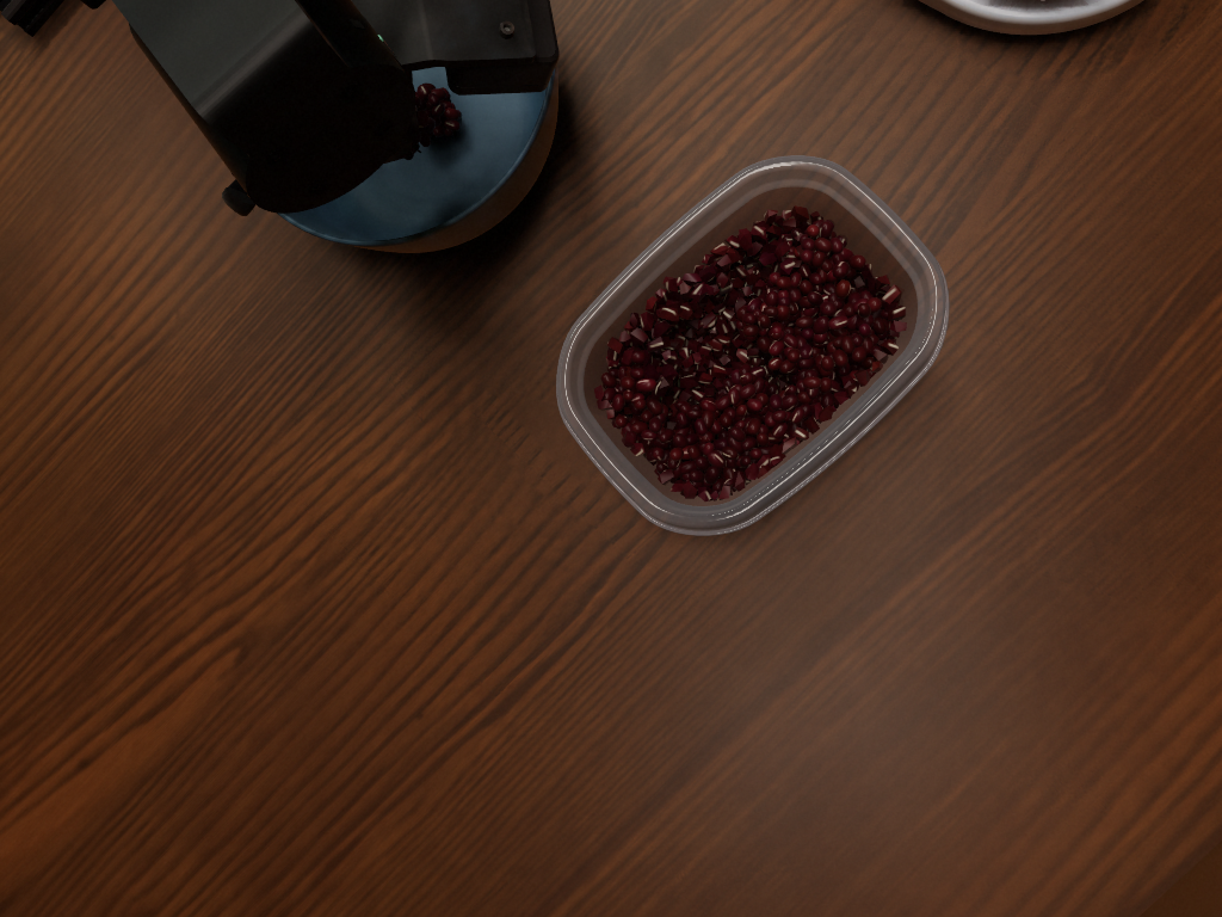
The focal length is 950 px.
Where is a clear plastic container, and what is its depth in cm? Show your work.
Pixel: (775, 178)
Opposite edges: (606, 477), (896, 213)
Span in the image = sqrt((896 - 606)**2 + (477 - 213)**2) = 392 px
Actual span ~ 16.0 cm
Distance = focal length * actual span / span in the image = 950 * 16.0 / 392 = 38.8 cm
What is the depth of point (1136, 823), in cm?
41.6
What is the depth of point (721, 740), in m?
0.454
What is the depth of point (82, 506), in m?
0.535
